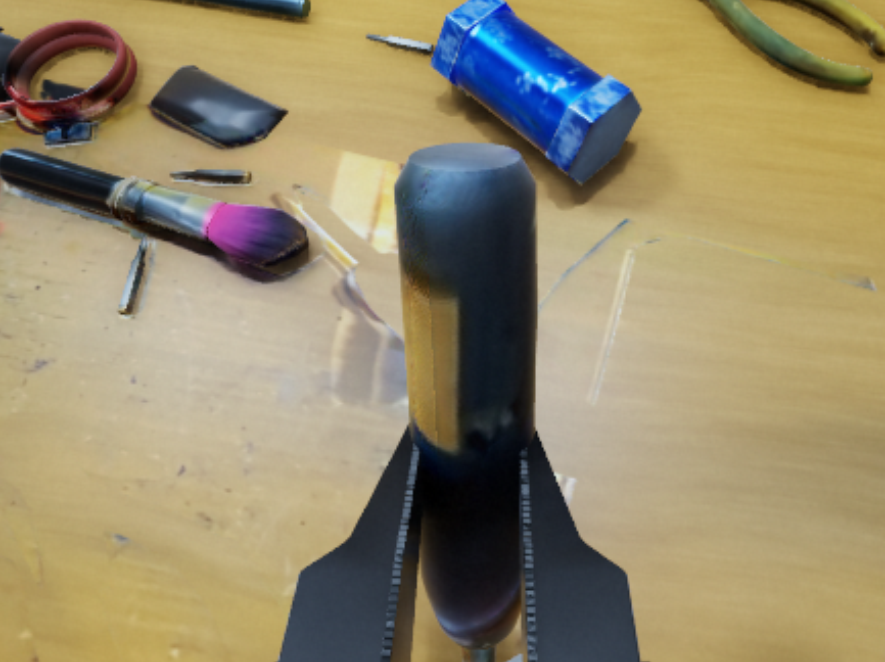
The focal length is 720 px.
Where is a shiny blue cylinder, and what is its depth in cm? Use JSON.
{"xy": [473, 50], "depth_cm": 24.7}
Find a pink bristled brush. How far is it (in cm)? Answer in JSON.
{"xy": [48, 174], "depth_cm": 24.2}
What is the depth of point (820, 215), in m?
0.247
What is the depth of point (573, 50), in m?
0.286
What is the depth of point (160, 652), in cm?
18.2
